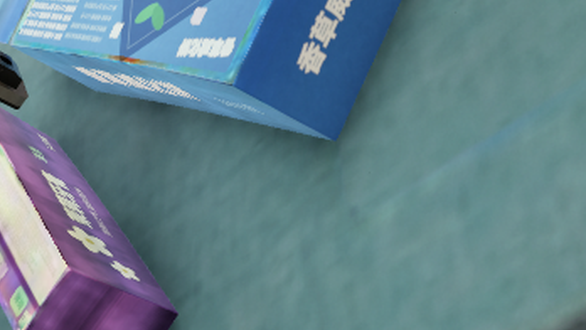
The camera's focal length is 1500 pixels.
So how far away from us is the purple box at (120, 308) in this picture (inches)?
Around 24.0 in.
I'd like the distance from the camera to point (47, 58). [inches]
Around 28.4 in.
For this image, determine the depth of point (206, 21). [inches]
Around 23.5 in.
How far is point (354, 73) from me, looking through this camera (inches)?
Around 23.4 in.
